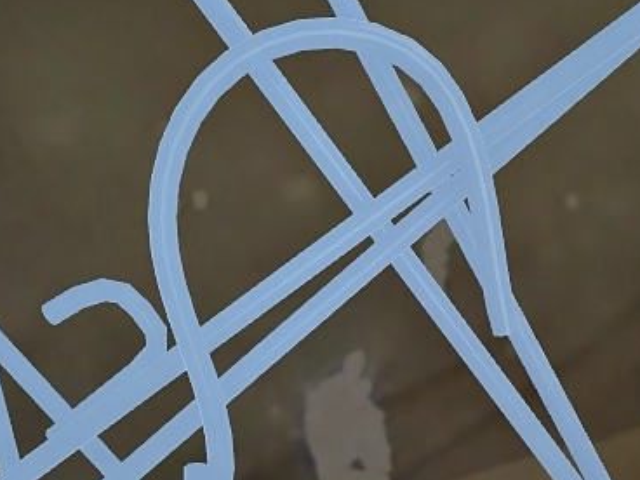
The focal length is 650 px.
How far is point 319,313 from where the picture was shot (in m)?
0.115

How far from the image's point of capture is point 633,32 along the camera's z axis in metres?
0.116

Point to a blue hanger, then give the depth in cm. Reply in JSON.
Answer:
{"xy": [169, 160], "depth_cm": 10.3}

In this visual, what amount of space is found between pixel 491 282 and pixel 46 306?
0.274 ft

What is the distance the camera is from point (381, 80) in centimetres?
12.3

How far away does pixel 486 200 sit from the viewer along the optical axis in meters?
0.108

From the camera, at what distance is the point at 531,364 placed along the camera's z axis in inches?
5.05

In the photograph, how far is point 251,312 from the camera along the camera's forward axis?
0.360 feet

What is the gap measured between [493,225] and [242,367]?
0.160 feet

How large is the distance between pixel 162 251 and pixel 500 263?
0.055m

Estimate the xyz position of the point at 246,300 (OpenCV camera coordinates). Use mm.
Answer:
(-13, 11, 110)

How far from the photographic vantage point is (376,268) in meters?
0.116

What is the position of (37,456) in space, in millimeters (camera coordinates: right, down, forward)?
(-50, 38, 106)

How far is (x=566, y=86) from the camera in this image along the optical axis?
0.115m
